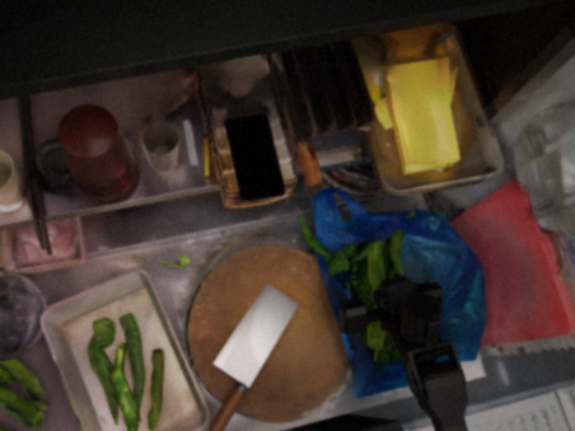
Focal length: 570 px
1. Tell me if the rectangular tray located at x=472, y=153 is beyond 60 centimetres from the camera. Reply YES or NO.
YES
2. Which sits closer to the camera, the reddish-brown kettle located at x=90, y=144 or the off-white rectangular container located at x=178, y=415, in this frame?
the reddish-brown kettle
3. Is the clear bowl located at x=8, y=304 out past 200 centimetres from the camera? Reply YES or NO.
NO
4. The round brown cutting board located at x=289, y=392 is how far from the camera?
121.2 centimetres
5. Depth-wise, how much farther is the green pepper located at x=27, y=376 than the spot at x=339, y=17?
39.9 centimetres
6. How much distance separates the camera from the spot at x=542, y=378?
225.9 centimetres
